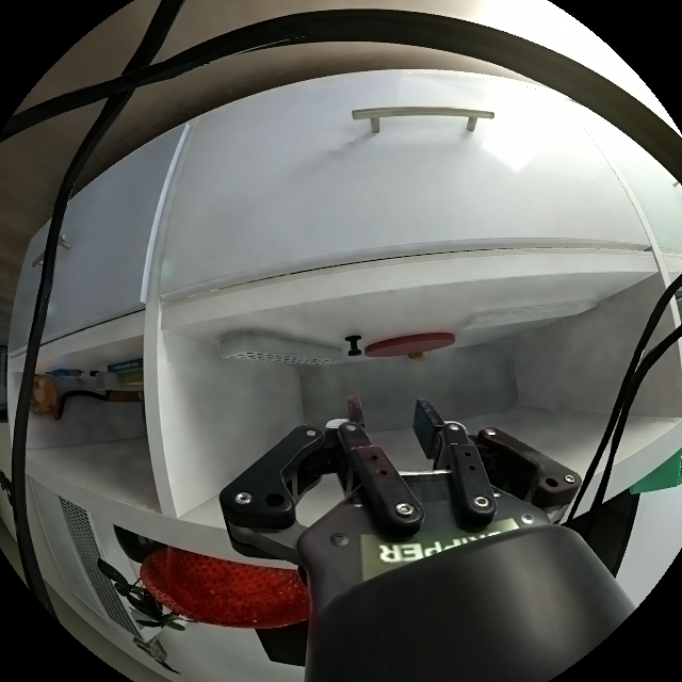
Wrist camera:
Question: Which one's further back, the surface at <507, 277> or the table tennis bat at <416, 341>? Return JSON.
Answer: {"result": "table tennis bat at <416, 341>"}

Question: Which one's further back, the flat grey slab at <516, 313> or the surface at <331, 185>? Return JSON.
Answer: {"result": "flat grey slab at <516, 313>"}

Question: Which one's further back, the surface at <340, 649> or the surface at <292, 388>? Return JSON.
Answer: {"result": "surface at <292, 388>"}

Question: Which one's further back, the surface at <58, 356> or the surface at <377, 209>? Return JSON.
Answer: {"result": "surface at <58, 356>"}

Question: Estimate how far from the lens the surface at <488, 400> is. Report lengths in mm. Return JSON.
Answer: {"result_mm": 565}

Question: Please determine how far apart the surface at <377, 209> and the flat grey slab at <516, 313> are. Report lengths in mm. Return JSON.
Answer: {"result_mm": 202}

